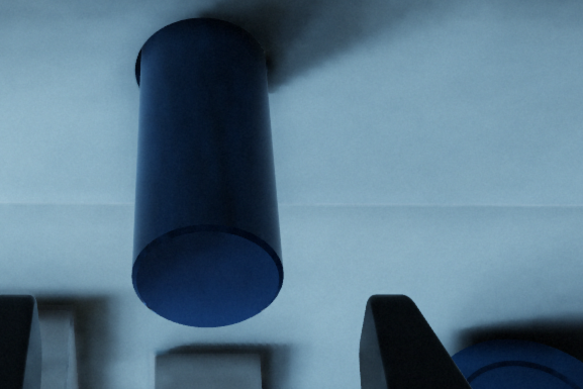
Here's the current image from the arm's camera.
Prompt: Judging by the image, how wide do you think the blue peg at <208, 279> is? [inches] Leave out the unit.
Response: 0.6

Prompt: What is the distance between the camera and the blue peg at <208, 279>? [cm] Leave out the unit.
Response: 12.9

